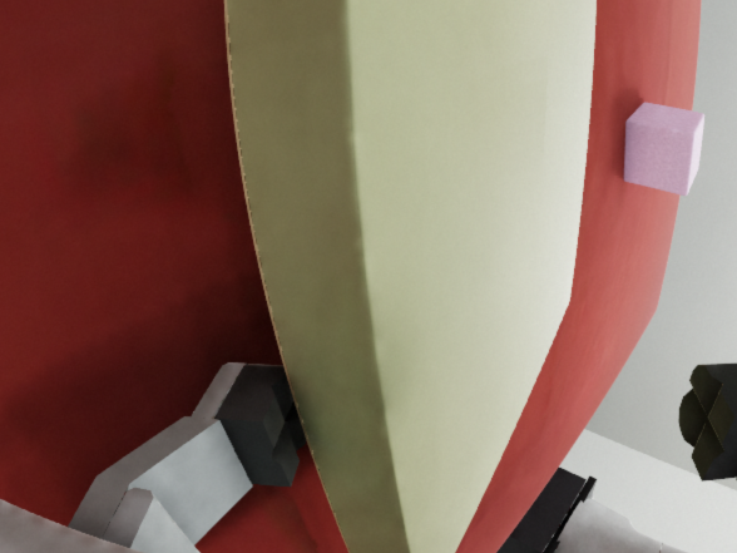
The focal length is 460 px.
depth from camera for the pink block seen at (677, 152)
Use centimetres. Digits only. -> 28.9
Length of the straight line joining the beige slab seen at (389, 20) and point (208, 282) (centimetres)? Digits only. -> 8.1
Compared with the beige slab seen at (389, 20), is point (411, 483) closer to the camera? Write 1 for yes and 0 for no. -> 0
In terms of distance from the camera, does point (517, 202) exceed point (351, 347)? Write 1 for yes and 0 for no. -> 1
